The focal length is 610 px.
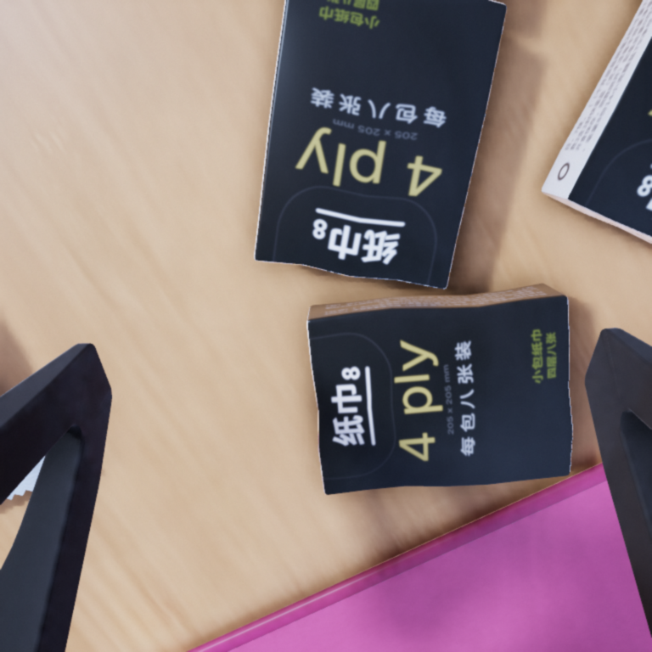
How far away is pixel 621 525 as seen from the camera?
0.105m

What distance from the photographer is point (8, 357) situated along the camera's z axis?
173mm

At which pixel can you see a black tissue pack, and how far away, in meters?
(463, 359), 0.149 meters

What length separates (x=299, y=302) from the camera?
0.552ft

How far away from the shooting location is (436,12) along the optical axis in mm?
130

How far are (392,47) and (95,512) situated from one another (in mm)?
152

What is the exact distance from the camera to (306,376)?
6.83 inches

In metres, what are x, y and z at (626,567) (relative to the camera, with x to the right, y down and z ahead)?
(0.089, 0.072, 0.183)

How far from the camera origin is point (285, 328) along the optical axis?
0.558 feet

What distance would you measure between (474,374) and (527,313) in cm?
1.9

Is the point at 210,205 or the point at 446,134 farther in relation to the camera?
the point at 210,205

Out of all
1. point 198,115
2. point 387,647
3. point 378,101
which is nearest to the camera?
point 378,101

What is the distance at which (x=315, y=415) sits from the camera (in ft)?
0.578

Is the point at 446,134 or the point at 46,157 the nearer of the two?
the point at 446,134

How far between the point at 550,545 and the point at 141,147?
0.527ft

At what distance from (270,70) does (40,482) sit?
10.9 centimetres

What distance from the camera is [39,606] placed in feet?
0.308

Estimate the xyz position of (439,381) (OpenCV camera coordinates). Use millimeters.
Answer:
(28, 14, 150)
